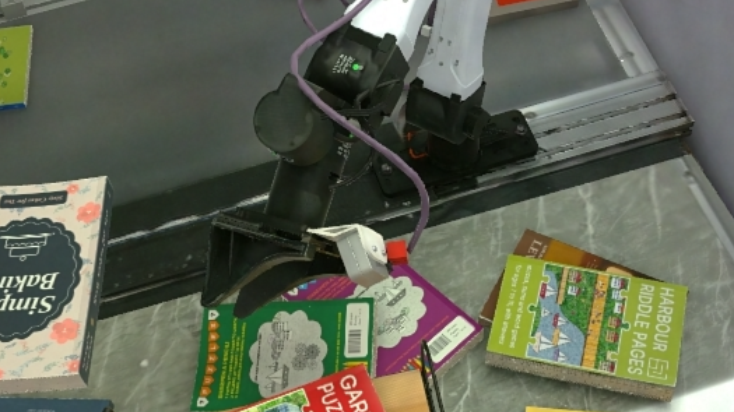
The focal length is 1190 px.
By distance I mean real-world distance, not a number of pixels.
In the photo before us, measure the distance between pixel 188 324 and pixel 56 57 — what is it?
0.477 m

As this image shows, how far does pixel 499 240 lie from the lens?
141.6 centimetres

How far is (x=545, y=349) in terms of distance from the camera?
4.207 ft

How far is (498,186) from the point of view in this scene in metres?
1.477

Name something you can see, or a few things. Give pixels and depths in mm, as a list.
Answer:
- light green book [548,316]: 1308 mm

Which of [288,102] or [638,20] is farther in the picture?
[638,20]

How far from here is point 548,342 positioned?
1.288 metres

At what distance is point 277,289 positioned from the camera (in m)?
1.140

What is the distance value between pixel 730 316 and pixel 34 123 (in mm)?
902

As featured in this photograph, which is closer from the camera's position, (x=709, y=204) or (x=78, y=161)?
(x=709, y=204)

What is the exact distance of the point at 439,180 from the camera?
1451mm

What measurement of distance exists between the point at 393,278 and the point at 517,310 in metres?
0.148

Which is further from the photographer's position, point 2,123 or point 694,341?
point 2,123

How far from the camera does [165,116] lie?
5.096 ft

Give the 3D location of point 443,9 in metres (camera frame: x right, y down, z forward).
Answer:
(0.082, -0.211, 1.281)

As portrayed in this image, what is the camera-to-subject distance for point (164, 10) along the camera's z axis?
1666 millimetres

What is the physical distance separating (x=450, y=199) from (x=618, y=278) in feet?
0.790

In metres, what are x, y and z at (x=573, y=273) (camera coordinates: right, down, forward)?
(0.231, 0.075, 1.339)
